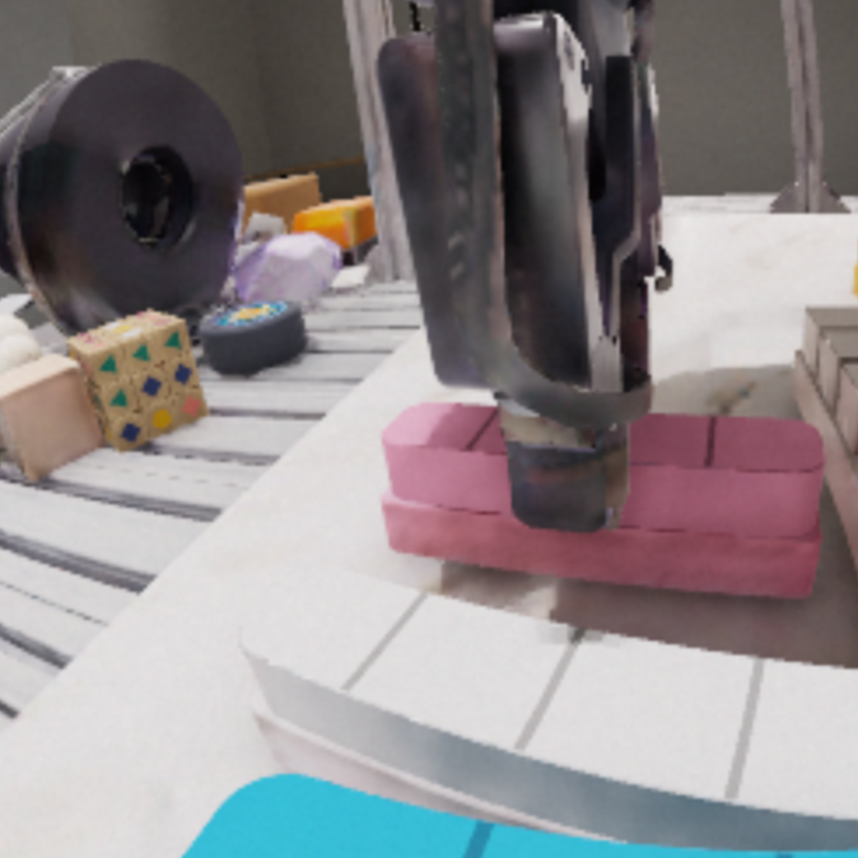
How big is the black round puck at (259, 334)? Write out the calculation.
Physical size: about 6.4 cm
Endpoints: (203, 346), (304, 326)
Size in the image = sqrt((304 - 203)^2 + (346 - 326)^2) = 103 px
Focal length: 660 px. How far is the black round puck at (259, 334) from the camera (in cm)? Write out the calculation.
Distance = focal length * physical size / size in the image = 660 * 6.4 / 103 = 41.0 cm
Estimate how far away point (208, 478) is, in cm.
27.1
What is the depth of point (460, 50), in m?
0.074
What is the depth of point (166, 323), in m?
0.313
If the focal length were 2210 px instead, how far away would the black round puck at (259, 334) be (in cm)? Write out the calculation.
Distance = focal length * physical size / size in the image = 2210 * 6.4 / 103 = 137.3 cm
